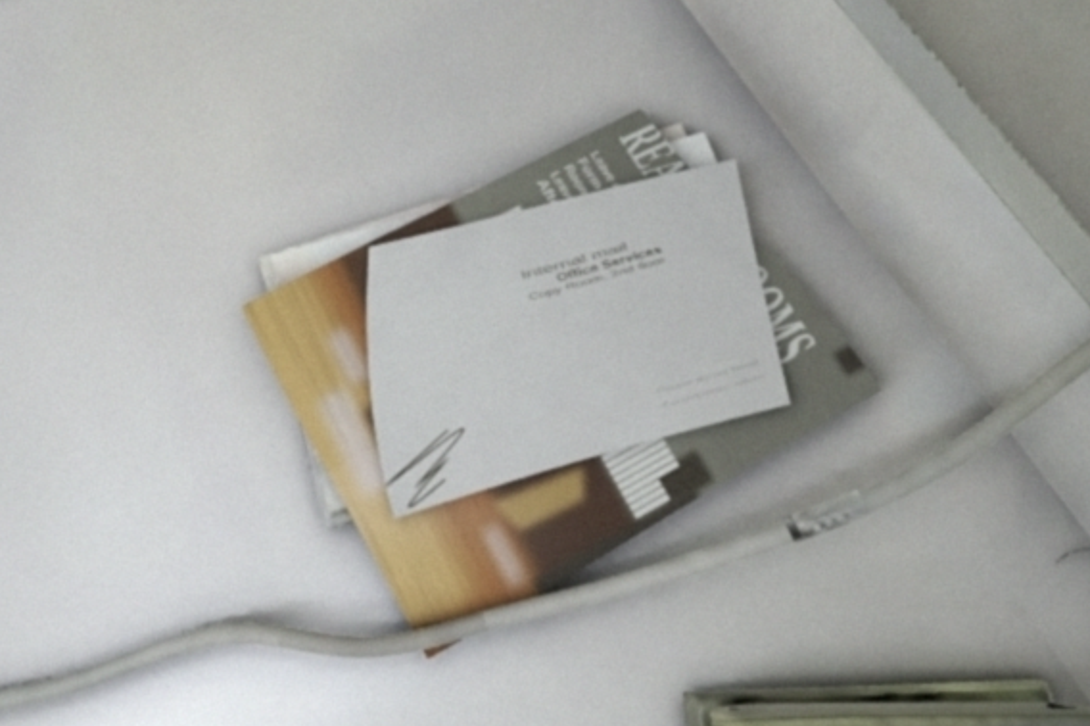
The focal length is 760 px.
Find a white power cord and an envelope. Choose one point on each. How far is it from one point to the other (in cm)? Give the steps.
White power cord: at (839, 508), depth ~ 33.4 cm
Envelope: at (486, 321), depth ~ 41.4 cm
Difference in the image plane ~ 17.2 cm
Depth difference = 41.4 - 33.4 = 8.0 cm
Total distance = sqrt(difference in the image plane**2 + depth difference**2) = sqrt(17.2**2 + 8.0**2) = 19.0 cm
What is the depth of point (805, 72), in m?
0.427
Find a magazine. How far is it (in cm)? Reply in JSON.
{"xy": [511, 552], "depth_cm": 38.7}
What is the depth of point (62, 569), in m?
0.415
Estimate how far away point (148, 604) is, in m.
0.408
